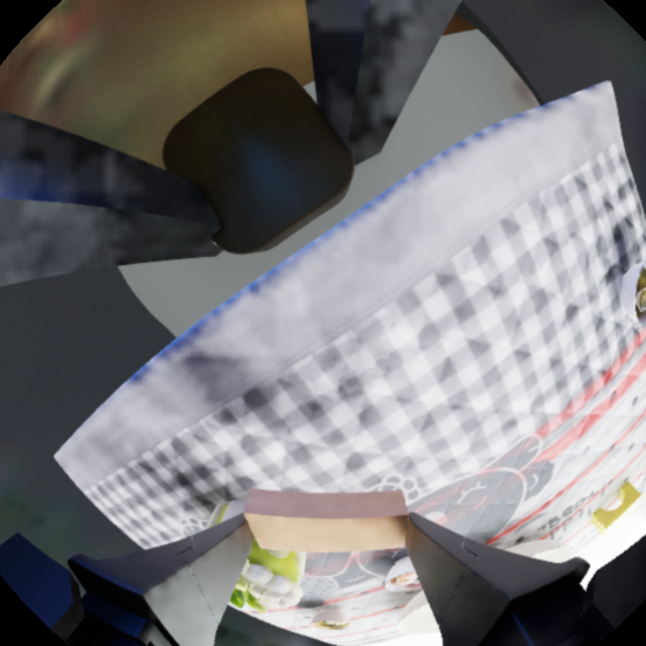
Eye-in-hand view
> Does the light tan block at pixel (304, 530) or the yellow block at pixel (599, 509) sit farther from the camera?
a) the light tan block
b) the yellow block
b)
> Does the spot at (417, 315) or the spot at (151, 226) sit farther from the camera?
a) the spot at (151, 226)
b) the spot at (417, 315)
a)
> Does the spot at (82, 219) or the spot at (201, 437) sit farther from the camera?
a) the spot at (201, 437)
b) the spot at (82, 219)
b)
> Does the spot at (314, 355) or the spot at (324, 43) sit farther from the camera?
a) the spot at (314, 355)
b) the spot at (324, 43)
b)
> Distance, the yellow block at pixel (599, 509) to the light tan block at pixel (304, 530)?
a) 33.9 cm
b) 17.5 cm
a)
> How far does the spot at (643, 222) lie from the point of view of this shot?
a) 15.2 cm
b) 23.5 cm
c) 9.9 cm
c)
